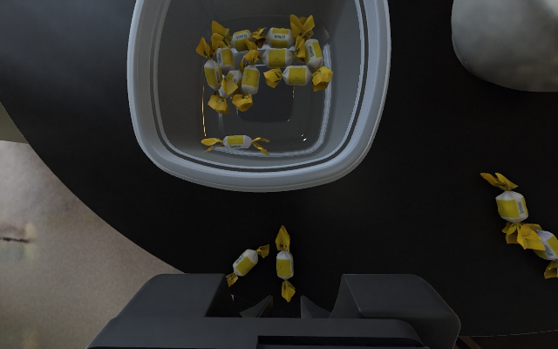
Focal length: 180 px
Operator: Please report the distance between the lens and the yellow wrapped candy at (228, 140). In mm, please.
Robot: 165 mm.
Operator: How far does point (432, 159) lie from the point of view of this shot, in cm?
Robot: It's 16.6 cm away.
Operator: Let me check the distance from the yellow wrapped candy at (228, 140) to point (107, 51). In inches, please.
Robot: Estimated: 6.8 in.
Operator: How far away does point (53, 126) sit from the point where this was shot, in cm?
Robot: I'd estimate 20.0 cm.
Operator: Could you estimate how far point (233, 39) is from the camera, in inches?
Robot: About 6.7 in from the camera.
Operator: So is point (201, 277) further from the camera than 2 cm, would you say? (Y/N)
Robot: Y
